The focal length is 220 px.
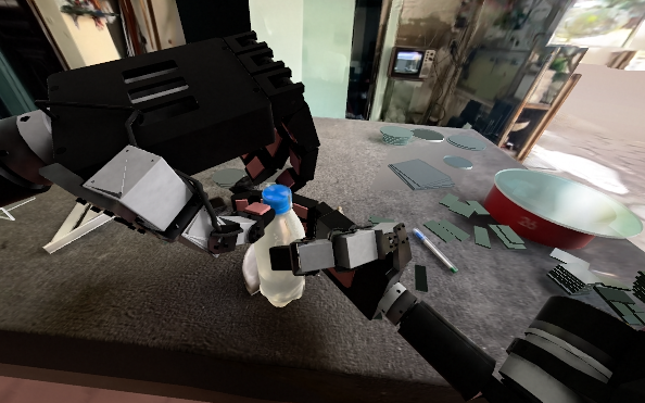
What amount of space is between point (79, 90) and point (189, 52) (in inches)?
3.23

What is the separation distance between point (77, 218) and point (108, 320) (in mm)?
336

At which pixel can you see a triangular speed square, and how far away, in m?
[70, 235], 0.491 m

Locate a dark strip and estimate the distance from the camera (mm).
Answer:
(420, 275), 486 mm

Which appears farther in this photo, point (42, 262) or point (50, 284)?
point (42, 262)

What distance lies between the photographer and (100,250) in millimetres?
482

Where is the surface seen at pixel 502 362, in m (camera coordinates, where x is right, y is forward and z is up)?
(0.291, 0.371, -0.260)

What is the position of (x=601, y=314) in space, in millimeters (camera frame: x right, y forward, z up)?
(252, 210, -102)

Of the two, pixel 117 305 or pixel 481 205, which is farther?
pixel 481 205

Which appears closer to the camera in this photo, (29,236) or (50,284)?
(50,284)

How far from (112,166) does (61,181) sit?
2.3 cm

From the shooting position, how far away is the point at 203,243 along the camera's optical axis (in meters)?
0.16

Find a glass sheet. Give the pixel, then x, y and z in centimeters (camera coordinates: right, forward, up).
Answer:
[418,172], at (35.2, 82.8, 10.9)

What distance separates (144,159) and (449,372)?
1.048 feet

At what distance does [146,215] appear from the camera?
0.397ft

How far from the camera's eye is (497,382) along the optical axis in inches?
8.56

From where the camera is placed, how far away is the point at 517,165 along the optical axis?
3.211 feet

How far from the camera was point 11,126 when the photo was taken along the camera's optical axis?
0.13 m

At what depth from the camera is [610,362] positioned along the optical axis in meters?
0.19

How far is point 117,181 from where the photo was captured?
0.11m
